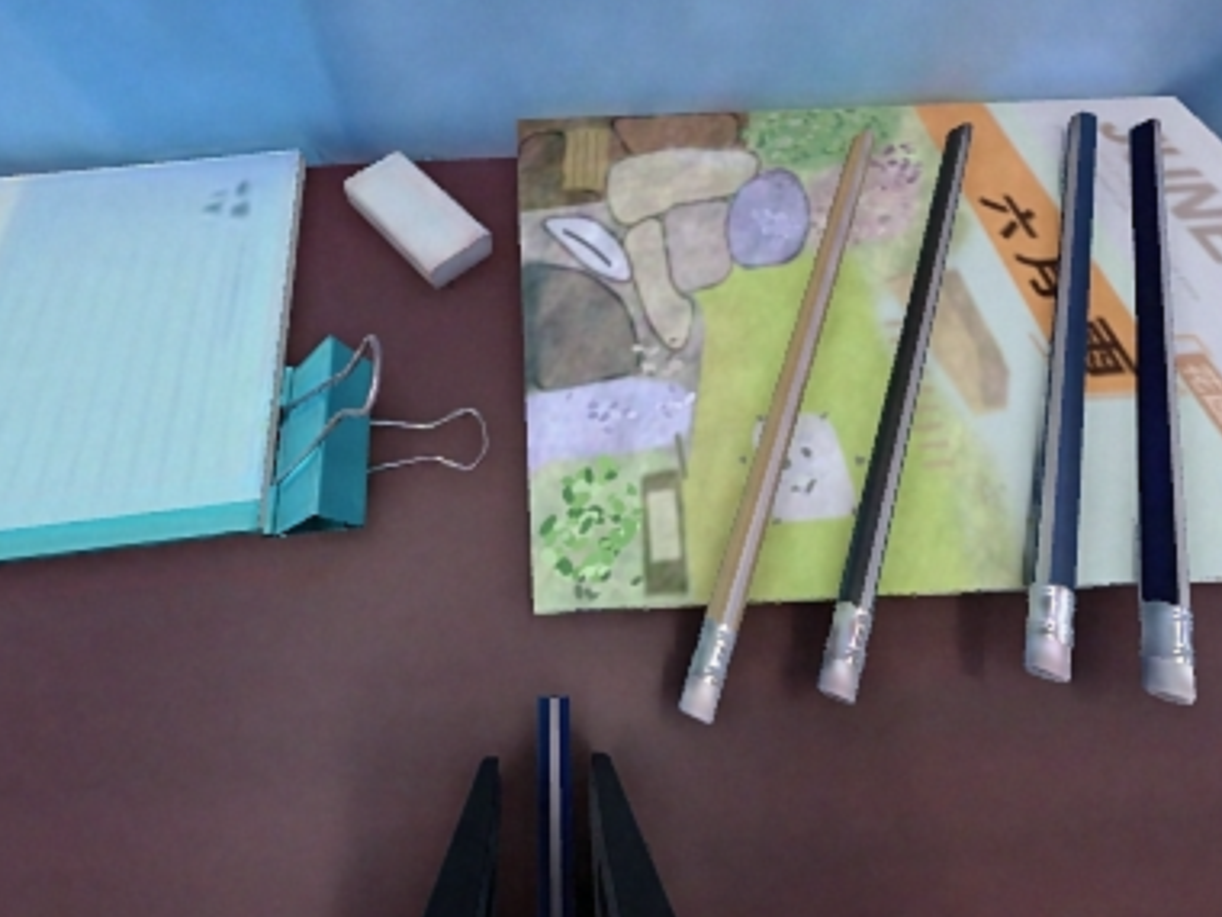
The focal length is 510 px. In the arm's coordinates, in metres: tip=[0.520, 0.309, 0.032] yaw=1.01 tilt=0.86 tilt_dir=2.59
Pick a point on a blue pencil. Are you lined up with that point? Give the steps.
Blue pencil: pixel (551, 709)
Spot straight below the gripper: (544, 764)
Gap right in the image ~ 0.002 m
Gap up in the image ~ 0.010 m
Image right, in the arm's axes = (cos(yaw), sin(yaw)) = (cos(1.01), sin(1.01)) = (0.532, 0.847)
Image up, in the arm's axes = (-sin(yaw), cos(yaw)) = (-0.847, 0.532)
Move = gap right * image right + gap up * image up = 0.002 * (0.532, 0.847) + 0.010 * (-0.847, 0.532) = (-0.007, 0.007) m
Target = tip + move = (0.520, 0.309) + (-0.007, 0.007) = (0.513, 0.316) m
Length of the move = sqrt((-0.007)**2 + 0.007**2) = 0.010 m
Lined up (within 0.02 m)? 0.010 < 0.02, so yes
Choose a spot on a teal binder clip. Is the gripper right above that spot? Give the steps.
Teal binder clip: pixel (307, 458)
Spot straight below the gripper: (544, 764)
Gap right in the image ~ -0.060 m
Gap up in the image ~ 0.066 m
Image right, in the arm's axes = (cos(yaw), sin(yaw)) = (cos(1.01), sin(1.01)) = (0.532, 0.847)
Image up, in the arm's axes = (-sin(yaw), cos(yaw)) = (-0.847, 0.532)
Move = gap right * image right + gap up * image up = -0.060 * (0.532, 0.847) + 0.066 * (-0.847, 0.532) = (-0.088, -0.016) m
Target = tip + move = (0.520, 0.309) + (-0.088, -0.016) = (0.432, 0.293) m
Length of the move = sqrt((-0.088)**2 + (-0.016)**2) = 0.089 m
Lined up (within 0.02 m)? 0.089 >= 0.02, so no
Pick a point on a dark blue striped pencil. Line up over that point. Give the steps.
Dark blue striped pencil: pixel (1059, 448)
Spot straight below the gripper: (544, 764)
Gap right in the image ~ 0.123 m
Gap up in the image ~ 0.067 m
Image right, in the arm's axes = (cos(yaw), sin(yaw)) = (cos(1.01), sin(1.01)) = (0.532, 0.847)
Image up, in the arm's axes = (-sin(yaw), cos(yaw)) = (-0.847, 0.532)
Move = gap right * image right + gap up * image up = 0.123 * (0.532, 0.847) + 0.067 * (-0.847, 0.532) = (0.009, 0.140) m
Target = tip + move = (0.520, 0.309) + (0.009, 0.140) = (0.529, 0.449) m
Length of the move = sqrt(0.009**2 + 0.140**2) = 0.140 m
Already lined up (within 0.02 m)? 0.140 >= 0.02, so no
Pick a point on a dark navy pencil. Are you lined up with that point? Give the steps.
Dark navy pencil: pixel (1156, 442)
Spot straight below the gripper: (544, 764)
Gap right in the image ~ 0.149 m
Gap up in the image ~ 0.069 m
Image right, in the arm's axes = (cos(yaw), sin(yaw)) = (cos(1.01), sin(1.01)) = (0.532, 0.847)
Image up, in the arm's axes = (-sin(yaw), cos(yaw)) = (-0.847, 0.532)
Move = gap right * image right + gap up * image up = 0.149 * (0.532, 0.847) + 0.069 * (-0.847, 0.532) = (0.021, 0.163) m
Target = tip + move = (0.520, 0.309) + (0.021, 0.163) = (0.541, 0.472) m
Length of the move = sqrt(0.021**2 + 0.163**2) = 0.164 m
Lined up (within 0.02 m)? 0.164 >= 0.02, so no
